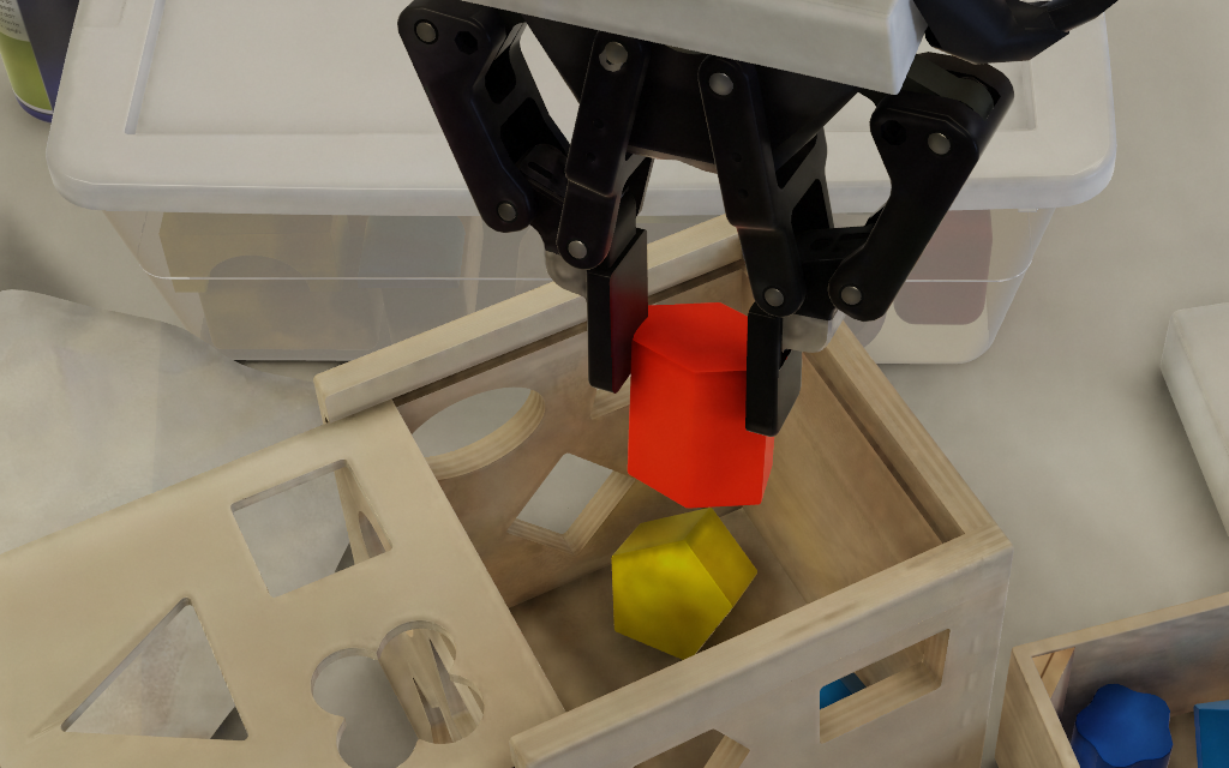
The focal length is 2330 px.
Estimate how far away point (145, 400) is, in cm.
74.5
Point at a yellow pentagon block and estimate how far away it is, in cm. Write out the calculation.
Pixel: (679, 583)
Edge pixels: (627, 637), (721, 521)
Span in pixels = √((721 - 627)² + (637 - 521)²) = 149 px
Physical span ≈ 4.6 cm
Depth = focal length · physical span / span in pixels = 2330 · 4.6 / 149 = 71.9 cm
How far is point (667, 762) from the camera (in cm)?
71.6
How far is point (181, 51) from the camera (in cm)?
76.8
